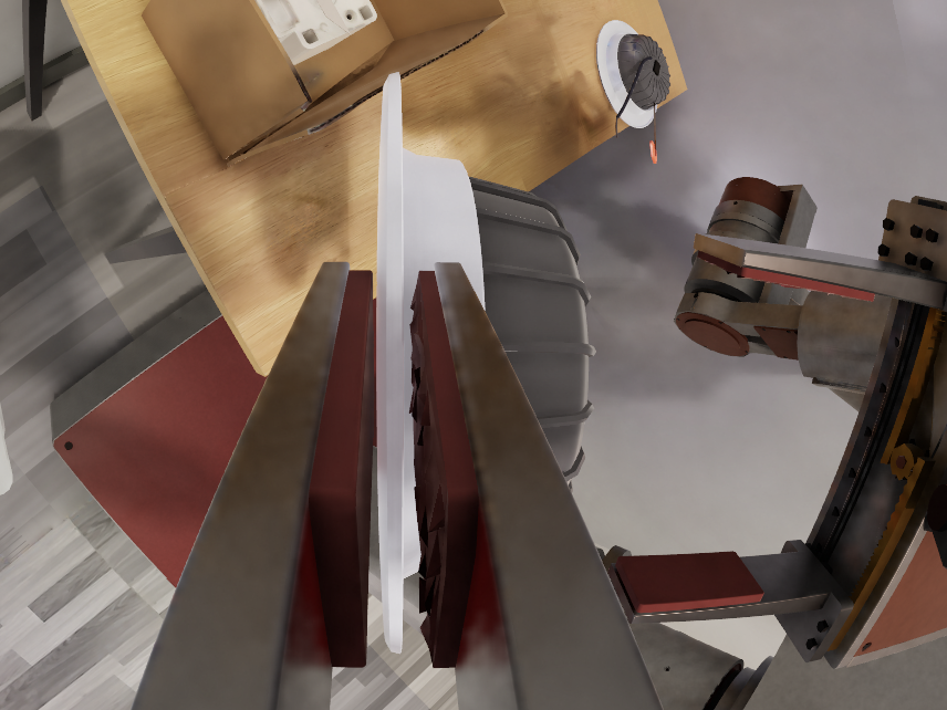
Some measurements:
the small cardboard box at (209, 37) left/right of gripper ... left
forward reach from the jaw tips to the small cardboard box at (209, 37) (centimetres) ... 22.7
the small cardboard box at (209, 37) vert. offset from the gripper axis, wrist cam (centimetres; use signs: + is down) ... -6.0
